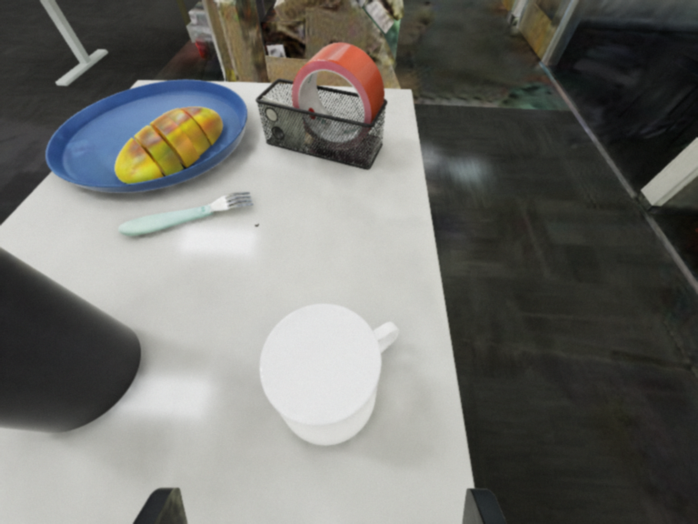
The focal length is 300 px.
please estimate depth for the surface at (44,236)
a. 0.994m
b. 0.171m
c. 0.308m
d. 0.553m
c

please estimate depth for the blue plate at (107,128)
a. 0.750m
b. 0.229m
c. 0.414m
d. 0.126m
c

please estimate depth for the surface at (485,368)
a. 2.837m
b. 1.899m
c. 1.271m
c

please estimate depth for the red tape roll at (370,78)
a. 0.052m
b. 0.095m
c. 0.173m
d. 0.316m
d

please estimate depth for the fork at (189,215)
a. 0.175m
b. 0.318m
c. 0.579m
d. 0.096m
b

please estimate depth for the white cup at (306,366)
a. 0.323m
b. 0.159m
b

